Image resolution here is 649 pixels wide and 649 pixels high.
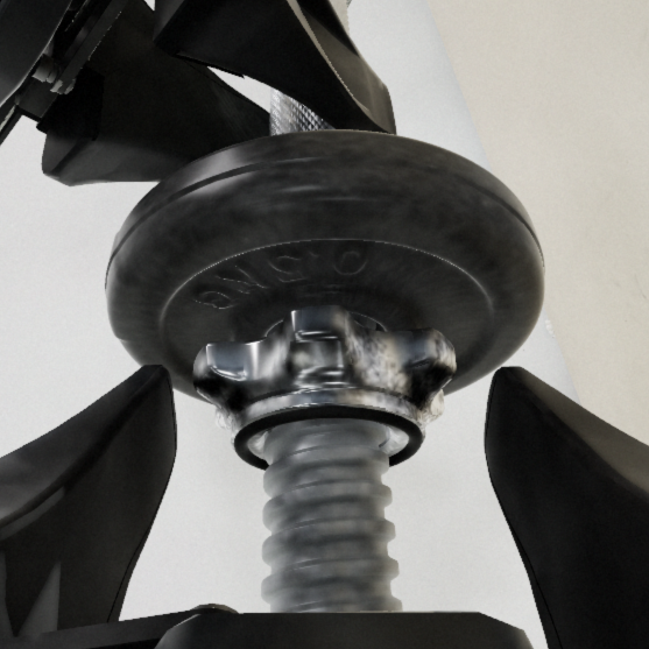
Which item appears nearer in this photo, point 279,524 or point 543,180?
point 279,524

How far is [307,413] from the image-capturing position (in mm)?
98

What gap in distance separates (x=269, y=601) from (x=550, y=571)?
47mm

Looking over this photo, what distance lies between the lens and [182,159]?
13.9 cm

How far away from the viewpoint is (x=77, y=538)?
7.9cm

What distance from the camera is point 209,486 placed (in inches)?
20.51

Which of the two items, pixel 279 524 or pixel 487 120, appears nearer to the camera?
pixel 279 524

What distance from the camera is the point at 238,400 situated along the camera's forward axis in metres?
0.11

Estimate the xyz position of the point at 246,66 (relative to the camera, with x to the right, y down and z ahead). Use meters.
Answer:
(-0.016, -0.052, 0.116)

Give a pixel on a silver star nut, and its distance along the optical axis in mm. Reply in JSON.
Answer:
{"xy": [263, 393], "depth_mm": 102}

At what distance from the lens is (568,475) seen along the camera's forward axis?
89 mm

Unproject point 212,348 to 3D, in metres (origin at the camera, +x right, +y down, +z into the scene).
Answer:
(-0.021, 0.005, 0.107)

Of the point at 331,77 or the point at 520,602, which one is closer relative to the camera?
the point at 331,77

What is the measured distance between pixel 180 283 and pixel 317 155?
35 mm

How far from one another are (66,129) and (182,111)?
2.9 centimetres

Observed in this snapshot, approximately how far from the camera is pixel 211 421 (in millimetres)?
521

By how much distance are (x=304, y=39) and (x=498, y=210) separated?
2.08 inches

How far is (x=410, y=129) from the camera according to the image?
546 millimetres
